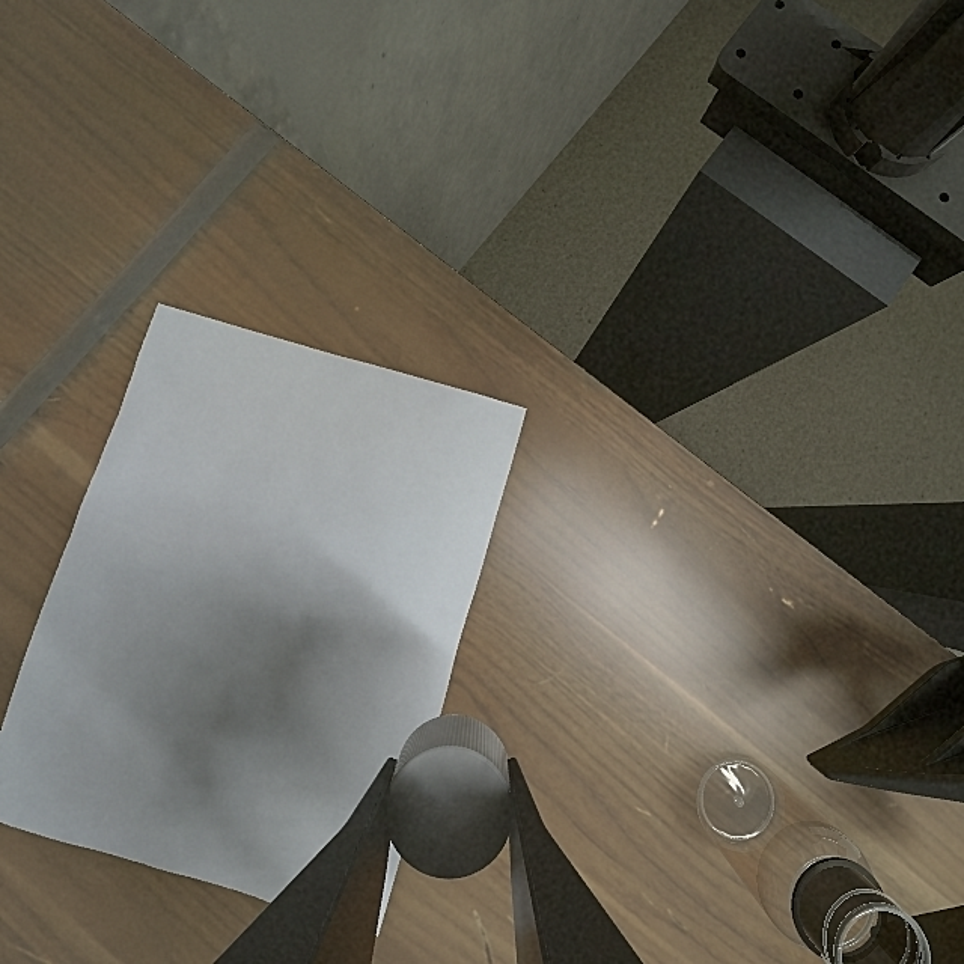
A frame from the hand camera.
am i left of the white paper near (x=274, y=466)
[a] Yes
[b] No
[b] No

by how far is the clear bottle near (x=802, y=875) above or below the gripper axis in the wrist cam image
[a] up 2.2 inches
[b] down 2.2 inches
[b] down 2.2 inches

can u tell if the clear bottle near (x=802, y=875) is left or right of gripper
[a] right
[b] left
[a] right

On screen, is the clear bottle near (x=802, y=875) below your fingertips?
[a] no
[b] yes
[b] yes

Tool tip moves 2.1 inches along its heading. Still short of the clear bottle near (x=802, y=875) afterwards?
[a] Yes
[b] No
[b] No

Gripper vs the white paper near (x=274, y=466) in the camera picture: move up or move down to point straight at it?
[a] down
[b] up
[b] up

